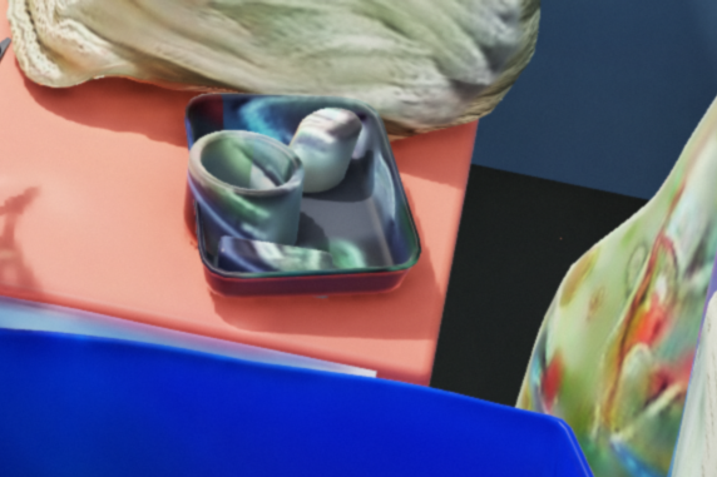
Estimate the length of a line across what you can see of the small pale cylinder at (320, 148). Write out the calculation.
True size ≈ 5.2 cm
Endpoints: (292, 138), (350, 160)
Size in pixels = √((350 − 292)² + (160 − 138)²) = 62 px
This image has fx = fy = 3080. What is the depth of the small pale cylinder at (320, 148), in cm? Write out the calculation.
Distance from the camera = focal length × true size / size in pixels = 3080 × 5.2 / 62 = 258.3 cm
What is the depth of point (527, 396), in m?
2.509
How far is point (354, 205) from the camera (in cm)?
252.8
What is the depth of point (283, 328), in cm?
242.5
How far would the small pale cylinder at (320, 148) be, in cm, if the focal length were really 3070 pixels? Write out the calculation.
Distance from the camera = focal length × true size / size in pixels = 3070 × 5.2 / 62 = 257.5 cm
